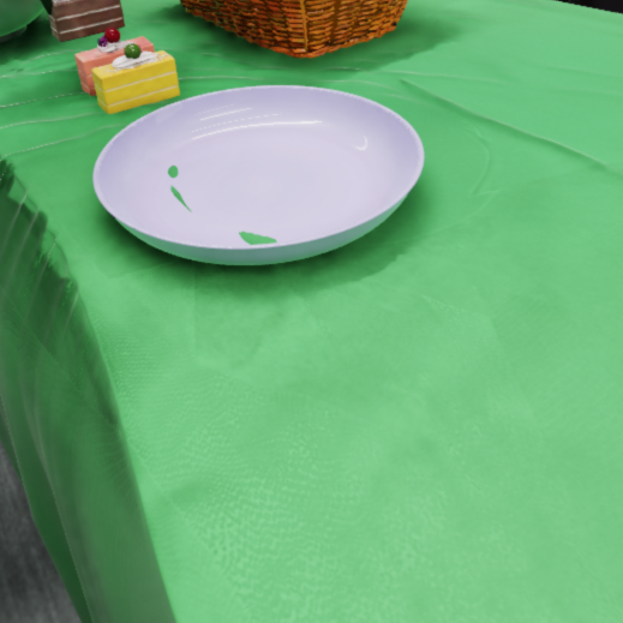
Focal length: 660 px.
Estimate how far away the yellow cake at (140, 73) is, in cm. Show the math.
Actual size ≈ 6.6 cm
Edges: (94, 85), (175, 64)
Apparent size = √((175 - 94)² + (85 - 64)²) = 84 px
Depth = focal length · actual size / apparent size = 660 · 6.6 / 84 = 51.9 cm
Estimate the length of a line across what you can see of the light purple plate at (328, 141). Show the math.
Actual size ≈ 19.5 cm
Edges: (95, 190), (423, 160)
Apparent size = √((423 - 95)² + (190 - 160)²) = 329 px
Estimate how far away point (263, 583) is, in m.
0.216
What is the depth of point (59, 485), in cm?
36.4
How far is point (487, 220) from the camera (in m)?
0.372
